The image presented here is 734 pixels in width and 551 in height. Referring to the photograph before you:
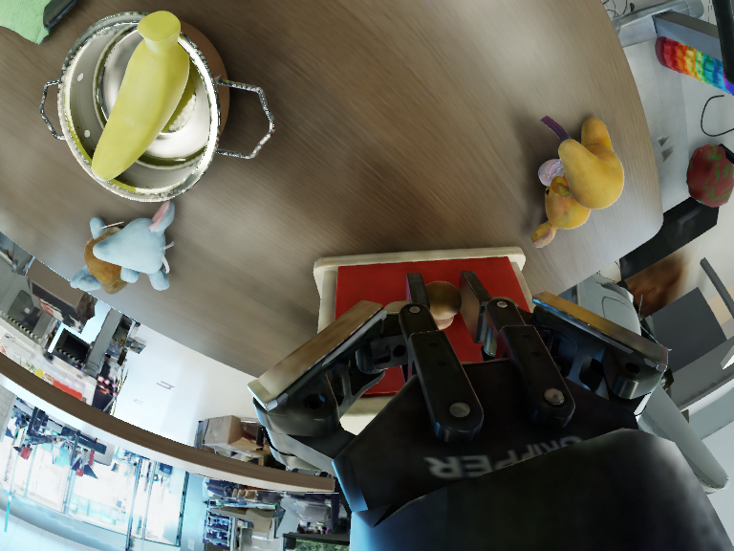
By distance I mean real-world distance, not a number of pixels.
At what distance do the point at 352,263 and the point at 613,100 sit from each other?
194 millimetres

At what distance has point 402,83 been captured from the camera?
13.4 centimetres

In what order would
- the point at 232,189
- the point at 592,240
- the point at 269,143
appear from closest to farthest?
the point at 269,143 < the point at 232,189 < the point at 592,240

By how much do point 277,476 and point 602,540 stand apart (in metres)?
0.323

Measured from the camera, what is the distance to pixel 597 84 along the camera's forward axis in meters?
0.121

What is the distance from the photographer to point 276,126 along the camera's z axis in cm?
15.0

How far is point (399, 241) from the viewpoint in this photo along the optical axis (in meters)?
0.209

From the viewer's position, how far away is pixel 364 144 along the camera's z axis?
159mm

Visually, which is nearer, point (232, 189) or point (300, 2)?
point (300, 2)

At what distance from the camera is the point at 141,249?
0.174 metres

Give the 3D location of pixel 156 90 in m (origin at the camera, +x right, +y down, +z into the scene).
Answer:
(-0.089, -0.078, 0.100)

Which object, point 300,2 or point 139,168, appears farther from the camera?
point 139,168

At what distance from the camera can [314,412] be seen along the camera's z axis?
0.076 meters

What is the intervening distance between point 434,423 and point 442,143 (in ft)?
0.454

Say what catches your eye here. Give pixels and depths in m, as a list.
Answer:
- orange plush toy (572,200): 0.146 m
- yellow banana (124,137): 0.116 m

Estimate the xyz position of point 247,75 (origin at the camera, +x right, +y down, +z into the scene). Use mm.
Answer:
(-58, -96, 128)

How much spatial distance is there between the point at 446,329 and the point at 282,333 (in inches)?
6.84

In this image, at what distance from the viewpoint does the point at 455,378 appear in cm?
7.9
